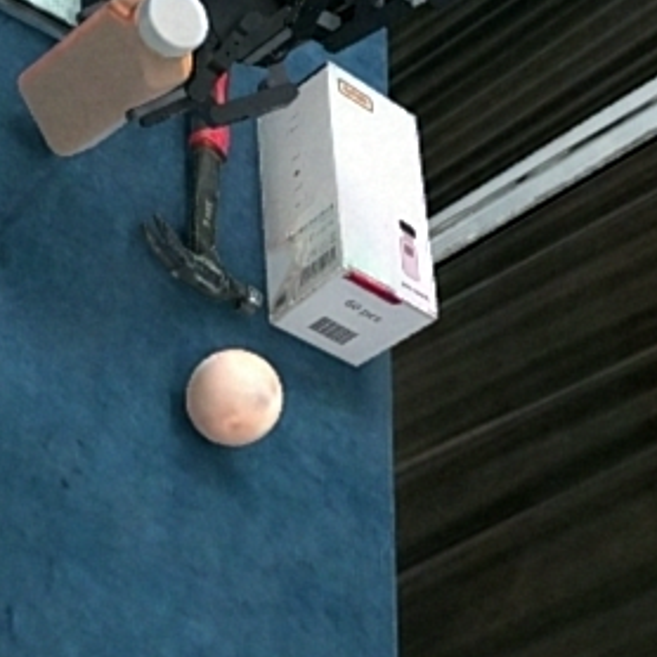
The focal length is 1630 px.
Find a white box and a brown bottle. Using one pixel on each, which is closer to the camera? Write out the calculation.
White box: pixel (332, 131), depth ≈ 123.9 cm
Brown bottle: pixel (74, 79), depth ≈ 102.3 cm
Comparison: 102.3 < 123.9
Closer: brown bottle
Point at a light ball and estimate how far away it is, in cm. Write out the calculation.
Position in the image: (246, 400)
Edges: (201, 431), (267, 364)
Apparent size = √((267 − 201)² + (431 − 364)²) = 94 px
True size ≈ 6.1 cm
Distance = focal length × true size ÷ apparent size = 1630 × 6.1 ÷ 94 = 105.8 cm
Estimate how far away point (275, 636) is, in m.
1.06
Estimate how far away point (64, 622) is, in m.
0.93
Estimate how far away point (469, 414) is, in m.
1.40
